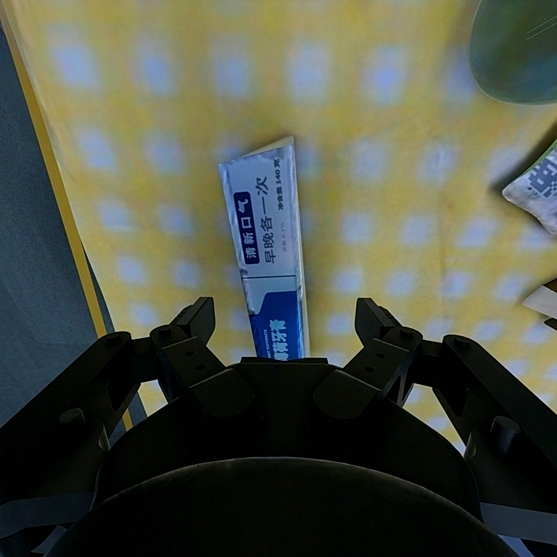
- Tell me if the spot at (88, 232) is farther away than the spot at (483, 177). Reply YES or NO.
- YES
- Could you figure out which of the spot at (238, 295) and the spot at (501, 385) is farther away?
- In terms of distance to the camera, between the spot at (238, 295) and the spot at (501, 385) the larger belongs to the spot at (238, 295).
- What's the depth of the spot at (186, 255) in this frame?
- The range from the camera to the spot at (186, 255) is 24.8 cm.
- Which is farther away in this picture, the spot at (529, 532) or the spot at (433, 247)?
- Between the spot at (529, 532) and the spot at (433, 247), the greater distance from the camera belongs to the spot at (433, 247).
